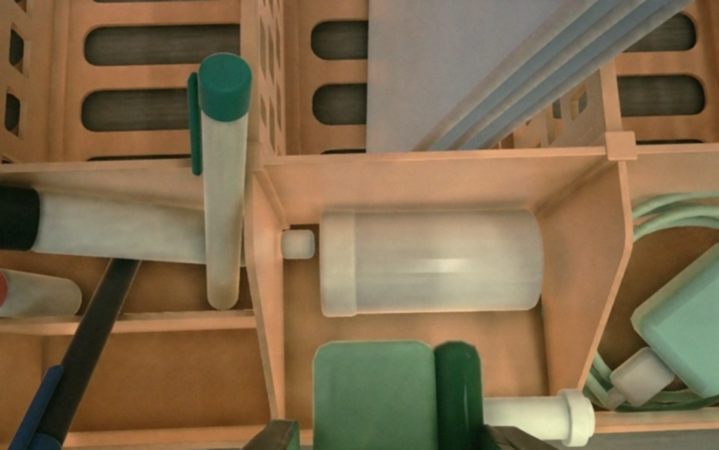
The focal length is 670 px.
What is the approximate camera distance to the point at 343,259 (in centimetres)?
17.7

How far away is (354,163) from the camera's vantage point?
146mm

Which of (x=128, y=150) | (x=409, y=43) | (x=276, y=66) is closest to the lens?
(x=409, y=43)

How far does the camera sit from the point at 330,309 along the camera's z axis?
0.183 meters

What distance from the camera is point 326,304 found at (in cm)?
18.1

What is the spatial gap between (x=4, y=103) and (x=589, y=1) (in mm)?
173

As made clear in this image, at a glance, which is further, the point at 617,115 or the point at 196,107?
the point at 617,115

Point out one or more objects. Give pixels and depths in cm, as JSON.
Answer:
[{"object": "pale pen", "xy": [223, 74], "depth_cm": 11.4}, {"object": "dark pen", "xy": [48, 403], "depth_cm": 13.3}, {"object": "pale cylinder", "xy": [387, 245], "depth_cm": 17.9}]

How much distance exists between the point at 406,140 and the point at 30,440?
110 millimetres

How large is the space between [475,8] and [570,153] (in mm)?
38

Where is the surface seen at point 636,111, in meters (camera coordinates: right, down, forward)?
(0.100, -0.041, 0.243)

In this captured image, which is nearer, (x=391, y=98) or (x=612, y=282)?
(x=612, y=282)

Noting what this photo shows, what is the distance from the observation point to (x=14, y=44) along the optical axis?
24.3cm

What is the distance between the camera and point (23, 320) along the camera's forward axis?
165 mm

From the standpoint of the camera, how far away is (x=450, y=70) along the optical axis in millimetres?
146

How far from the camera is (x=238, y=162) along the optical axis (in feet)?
0.431

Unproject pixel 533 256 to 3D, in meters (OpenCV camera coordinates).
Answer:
(0.046, 0.008, 0.179)

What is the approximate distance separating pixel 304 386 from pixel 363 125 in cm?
9.1
